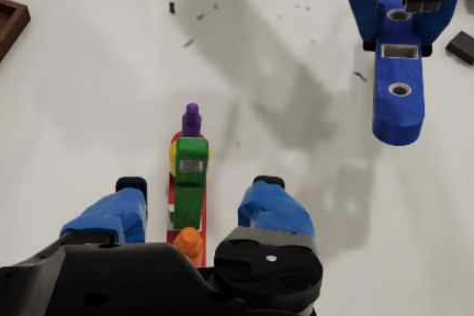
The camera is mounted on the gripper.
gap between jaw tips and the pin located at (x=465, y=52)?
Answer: 33.7 cm
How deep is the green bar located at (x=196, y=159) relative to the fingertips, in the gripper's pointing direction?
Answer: 8.5 cm
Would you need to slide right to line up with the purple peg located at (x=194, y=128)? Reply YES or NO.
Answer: YES
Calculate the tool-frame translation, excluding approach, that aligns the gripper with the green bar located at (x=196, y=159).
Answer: 1.0 cm right, then 1.6 cm down
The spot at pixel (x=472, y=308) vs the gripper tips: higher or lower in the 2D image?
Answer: lower
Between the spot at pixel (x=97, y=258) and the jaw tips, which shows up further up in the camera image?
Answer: the jaw tips
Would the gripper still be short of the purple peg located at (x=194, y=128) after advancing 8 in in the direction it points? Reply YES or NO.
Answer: NO
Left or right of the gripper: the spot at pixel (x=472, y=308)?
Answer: right
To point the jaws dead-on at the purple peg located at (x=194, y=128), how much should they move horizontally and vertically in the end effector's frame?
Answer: 1.1 cm right, then 1.4 cm down
